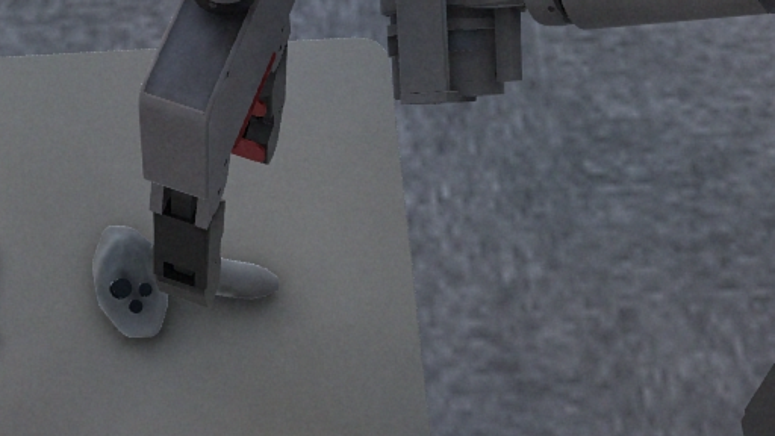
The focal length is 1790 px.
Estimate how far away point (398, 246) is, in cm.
147.0
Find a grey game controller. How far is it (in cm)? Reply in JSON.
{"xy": [117, 253], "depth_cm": 142.3}
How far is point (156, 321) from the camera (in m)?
1.417
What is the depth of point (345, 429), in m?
1.398
